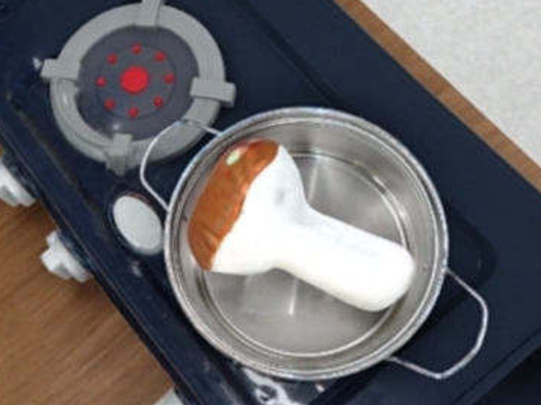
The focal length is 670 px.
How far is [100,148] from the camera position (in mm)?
289

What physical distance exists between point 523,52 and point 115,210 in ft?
3.145

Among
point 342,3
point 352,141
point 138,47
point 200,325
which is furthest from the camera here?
point 342,3

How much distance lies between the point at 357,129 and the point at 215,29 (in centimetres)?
9.6

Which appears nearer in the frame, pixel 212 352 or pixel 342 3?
pixel 212 352

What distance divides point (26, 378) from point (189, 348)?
0.321 feet

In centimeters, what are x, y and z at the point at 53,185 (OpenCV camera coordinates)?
(-9.6, -0.8, 28.8)

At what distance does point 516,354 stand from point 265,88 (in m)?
0.148

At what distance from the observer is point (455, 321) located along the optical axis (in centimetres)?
26.5

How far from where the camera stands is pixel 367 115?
0.290 meters

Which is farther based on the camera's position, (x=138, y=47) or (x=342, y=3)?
(x=342, y=3)

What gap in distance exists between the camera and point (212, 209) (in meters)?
0.223

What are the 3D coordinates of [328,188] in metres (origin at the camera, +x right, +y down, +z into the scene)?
(0.023, -0.006, 0.275)

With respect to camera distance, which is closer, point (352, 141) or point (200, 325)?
point (200, 325)

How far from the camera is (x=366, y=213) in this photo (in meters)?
0.272

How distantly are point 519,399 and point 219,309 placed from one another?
12.8 centimetres

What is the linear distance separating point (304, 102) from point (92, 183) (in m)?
0.100

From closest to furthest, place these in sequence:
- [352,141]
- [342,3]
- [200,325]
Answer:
[200,325] < [352,141] < [342,3]

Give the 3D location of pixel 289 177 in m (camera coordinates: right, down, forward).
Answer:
(0.006, -0.008, 0.231)

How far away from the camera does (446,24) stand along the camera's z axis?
3.640 feet

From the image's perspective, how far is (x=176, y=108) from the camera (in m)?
0.295

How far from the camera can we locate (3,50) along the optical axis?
1.011ft

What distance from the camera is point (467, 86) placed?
1.077 metres
